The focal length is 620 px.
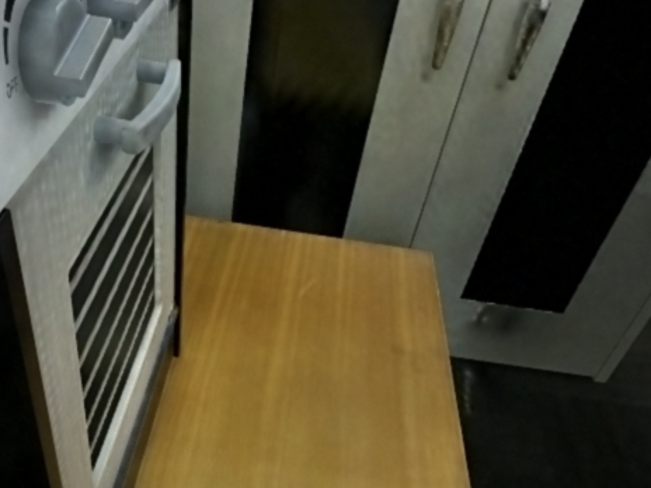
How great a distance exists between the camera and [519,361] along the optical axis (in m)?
1.236

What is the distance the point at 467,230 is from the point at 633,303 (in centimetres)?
34.8

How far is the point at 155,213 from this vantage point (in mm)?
512

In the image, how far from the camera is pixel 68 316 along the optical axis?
31.4cm

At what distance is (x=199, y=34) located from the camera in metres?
0.846

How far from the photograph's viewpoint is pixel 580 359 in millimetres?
1229

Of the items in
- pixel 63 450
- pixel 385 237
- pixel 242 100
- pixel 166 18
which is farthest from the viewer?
pixel 385 237

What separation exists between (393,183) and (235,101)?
0.918 feet

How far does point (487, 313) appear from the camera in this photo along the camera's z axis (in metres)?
1.159

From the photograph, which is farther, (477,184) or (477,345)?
(477,345)

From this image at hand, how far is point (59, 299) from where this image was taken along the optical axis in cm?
29.8

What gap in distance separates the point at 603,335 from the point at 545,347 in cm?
10.5

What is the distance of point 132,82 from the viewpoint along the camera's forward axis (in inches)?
14.42

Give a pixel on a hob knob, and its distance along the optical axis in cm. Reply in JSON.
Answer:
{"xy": [73, 35], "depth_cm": 21.9}

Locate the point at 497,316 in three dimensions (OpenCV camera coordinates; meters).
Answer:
(0.315, 0.133, 1.163)

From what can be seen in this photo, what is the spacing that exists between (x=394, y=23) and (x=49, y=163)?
0.667 m

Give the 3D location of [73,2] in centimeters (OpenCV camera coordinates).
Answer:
(-9.0, -8.7, 21.6)

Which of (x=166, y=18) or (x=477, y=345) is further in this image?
(x=477, y=345)
